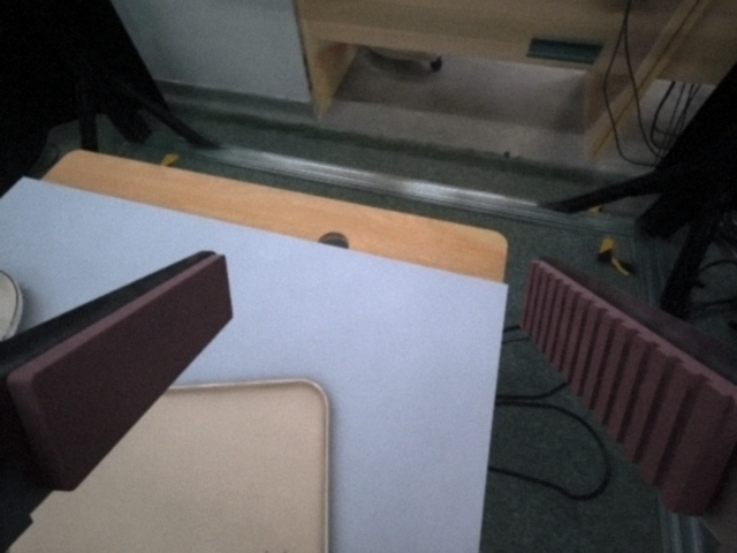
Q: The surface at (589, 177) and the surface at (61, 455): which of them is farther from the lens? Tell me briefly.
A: Probably the surface at (589, 177).
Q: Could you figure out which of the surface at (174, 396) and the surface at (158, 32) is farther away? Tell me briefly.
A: the surface at (158, 32)
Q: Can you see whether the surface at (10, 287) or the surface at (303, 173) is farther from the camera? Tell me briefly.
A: The surface at (303, 173).
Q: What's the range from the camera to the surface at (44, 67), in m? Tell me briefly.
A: 1.24 metres.
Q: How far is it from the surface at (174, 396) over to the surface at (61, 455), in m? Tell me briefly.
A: Straight line: 0.41 metres.
